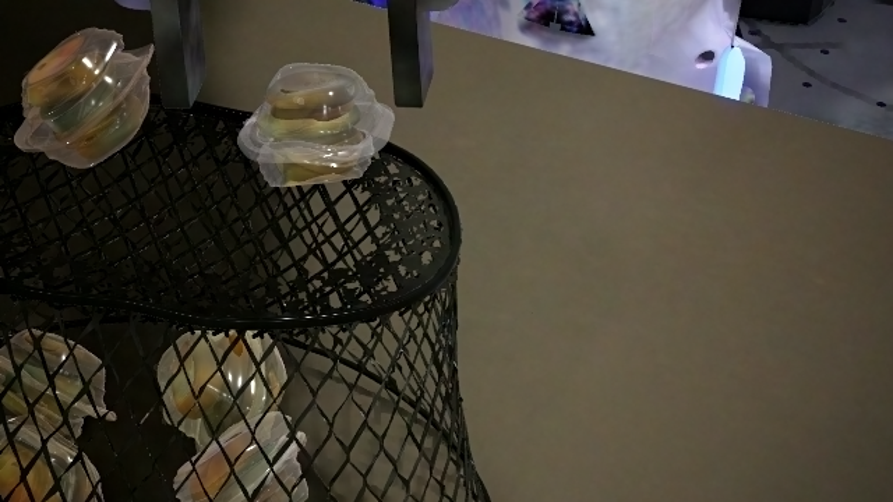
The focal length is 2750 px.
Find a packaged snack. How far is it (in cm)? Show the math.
Position in the image: (317, 120)
Edges: (270, 186), (357, 74)
Apparent size = sqrt((357 - 270)^2 + (186 - 74)^2) = 142 px
Physical size: about 4.0 cm
Depth = focal length * physical size / apparent size = 2750 * 4.0 / 142 = 77.5 cm
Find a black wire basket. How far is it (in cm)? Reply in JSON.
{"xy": [410, 299], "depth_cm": 74.8}
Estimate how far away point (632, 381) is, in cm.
91.1
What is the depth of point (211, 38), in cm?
107.5
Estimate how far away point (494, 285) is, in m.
0.95
